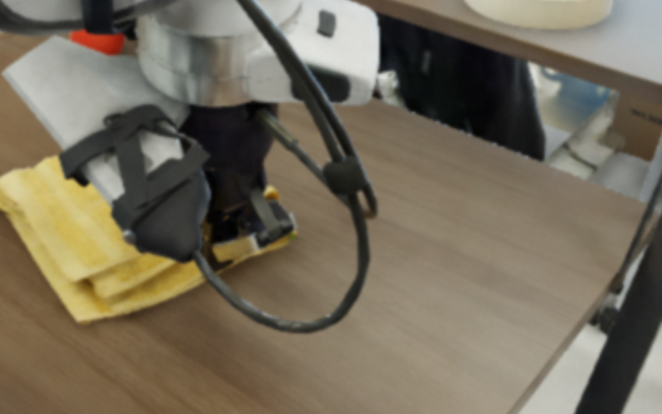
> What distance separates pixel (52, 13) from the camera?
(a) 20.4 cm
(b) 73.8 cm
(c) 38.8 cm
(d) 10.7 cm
(c) 38.8 cm
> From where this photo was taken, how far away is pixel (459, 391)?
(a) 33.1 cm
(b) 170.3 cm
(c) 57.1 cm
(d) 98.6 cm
(c) 57.1 cm
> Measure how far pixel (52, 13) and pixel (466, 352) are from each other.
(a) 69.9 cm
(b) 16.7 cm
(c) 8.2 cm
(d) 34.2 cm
(d) 34.2 cm
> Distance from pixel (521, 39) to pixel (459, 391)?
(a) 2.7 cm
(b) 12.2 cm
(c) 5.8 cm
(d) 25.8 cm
(d) 25.8 cm
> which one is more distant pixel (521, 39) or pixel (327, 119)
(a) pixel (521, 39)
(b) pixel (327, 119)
(a) pixel (521, 39)
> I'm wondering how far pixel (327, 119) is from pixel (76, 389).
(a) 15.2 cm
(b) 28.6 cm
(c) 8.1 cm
(b) 28.6 cm
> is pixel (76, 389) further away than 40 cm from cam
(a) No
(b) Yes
(b) Yes
